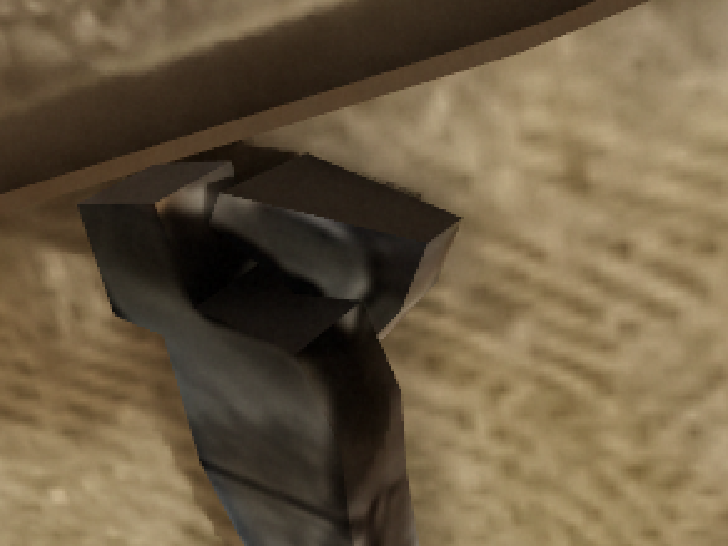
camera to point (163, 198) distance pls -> 140 millimetres.
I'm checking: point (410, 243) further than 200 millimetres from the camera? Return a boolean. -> False
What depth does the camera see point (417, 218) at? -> 146 millimetres.
